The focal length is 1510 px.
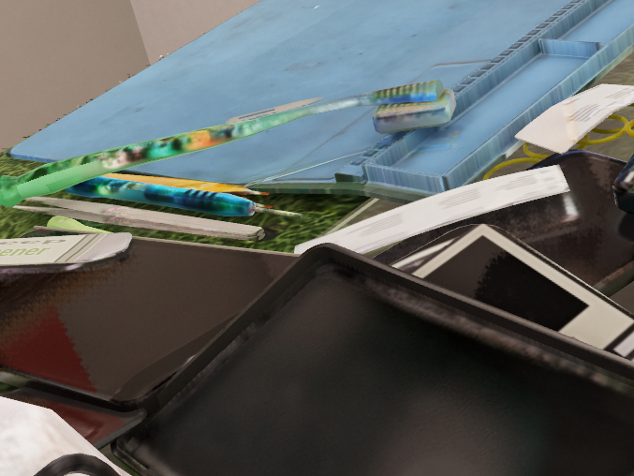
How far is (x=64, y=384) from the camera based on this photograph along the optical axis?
0.451 metres

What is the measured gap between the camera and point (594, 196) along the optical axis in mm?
486

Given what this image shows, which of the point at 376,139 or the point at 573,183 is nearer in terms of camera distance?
the point at 573,183

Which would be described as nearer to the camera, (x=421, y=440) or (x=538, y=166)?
(x=421, y=440)

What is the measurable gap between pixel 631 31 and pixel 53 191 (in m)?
0.238

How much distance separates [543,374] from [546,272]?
0.196 feet

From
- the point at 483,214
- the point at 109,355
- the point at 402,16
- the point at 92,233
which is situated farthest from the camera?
the point at 402,16

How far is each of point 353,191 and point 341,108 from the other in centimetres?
4.6

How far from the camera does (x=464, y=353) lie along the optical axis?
1.279ft

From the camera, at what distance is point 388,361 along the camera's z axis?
0.402 metres

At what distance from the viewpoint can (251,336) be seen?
0.439m

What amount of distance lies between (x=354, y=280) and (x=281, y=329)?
0.025 meters

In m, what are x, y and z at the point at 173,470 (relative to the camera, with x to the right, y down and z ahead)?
(-0.039, 0.063, 0.410)

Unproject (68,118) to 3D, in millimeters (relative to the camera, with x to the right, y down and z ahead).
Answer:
(-117, -56, 712)

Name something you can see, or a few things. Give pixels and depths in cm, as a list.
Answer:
- short white slip (548, 130): 53.7 cm
- tweezers (119, 217): 59.6 cm
- blue screwdriver (229, 200): 56.8 cm
- long white strip (518, 183): 49.4 cm
- green toothbrush (392, 116): 56.0 cm

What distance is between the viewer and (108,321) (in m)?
0.484

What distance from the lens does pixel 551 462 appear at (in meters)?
0.348

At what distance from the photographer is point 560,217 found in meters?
0.478
